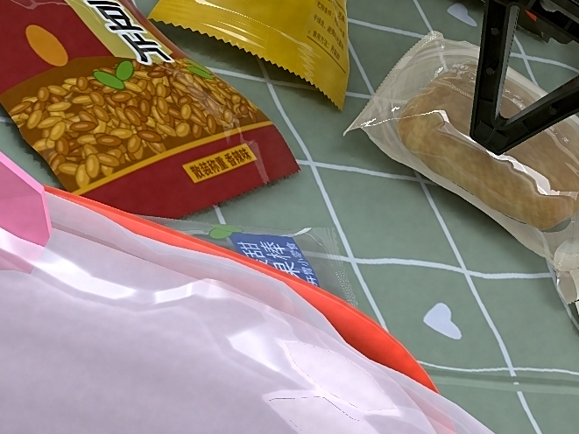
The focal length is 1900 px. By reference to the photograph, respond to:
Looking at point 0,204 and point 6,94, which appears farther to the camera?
point 6,94

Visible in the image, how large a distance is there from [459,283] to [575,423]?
0.067 metres

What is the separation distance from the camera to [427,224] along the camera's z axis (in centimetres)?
70.8

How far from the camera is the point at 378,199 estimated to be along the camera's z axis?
0.706m

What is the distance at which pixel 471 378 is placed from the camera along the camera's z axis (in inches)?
25.83

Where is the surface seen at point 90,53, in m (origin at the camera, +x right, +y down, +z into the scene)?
(-0.069, -0.057, 0.663)

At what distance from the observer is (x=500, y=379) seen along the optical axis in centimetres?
66.3

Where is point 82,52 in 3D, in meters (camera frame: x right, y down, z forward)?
(-0.072, -0.057, 0.661)

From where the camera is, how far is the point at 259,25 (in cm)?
72.2

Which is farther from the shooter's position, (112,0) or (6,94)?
(112,0)

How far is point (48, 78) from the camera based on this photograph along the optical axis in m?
0.647

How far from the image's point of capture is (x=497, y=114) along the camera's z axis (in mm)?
674

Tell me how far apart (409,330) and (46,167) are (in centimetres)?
13.7

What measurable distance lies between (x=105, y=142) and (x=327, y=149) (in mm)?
106

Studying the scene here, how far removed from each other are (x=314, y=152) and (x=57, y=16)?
0.110 m

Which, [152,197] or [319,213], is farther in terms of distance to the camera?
[319,213]

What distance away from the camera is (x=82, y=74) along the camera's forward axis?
2.148 ft

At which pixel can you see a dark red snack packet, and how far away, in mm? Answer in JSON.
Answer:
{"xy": [180, 133], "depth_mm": 660}
